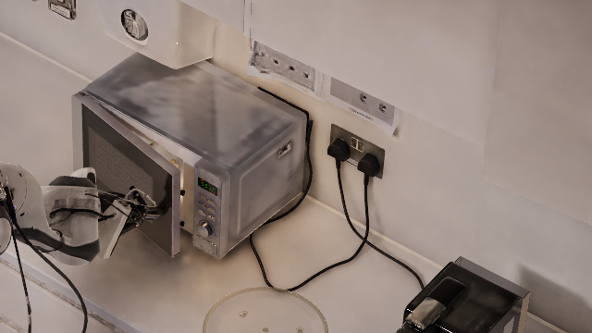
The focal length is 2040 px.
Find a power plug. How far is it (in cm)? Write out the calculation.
Pixel: (334, 151)
Endpoints: (330, 144), (345, 159)
Apparent size = √((345 − 330)² + (159 − 144)²) = 21 px
Physical size ≈ 4.9 cm
Distance = focal length × physical size ÷ apparent size = 2040 × 4.9 ÷ 21 = 476.0 cm
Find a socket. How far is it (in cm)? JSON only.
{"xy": [345, 134], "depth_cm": 453.7}
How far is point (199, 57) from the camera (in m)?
4.640
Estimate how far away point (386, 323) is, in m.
4.426
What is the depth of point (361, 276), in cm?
453.5
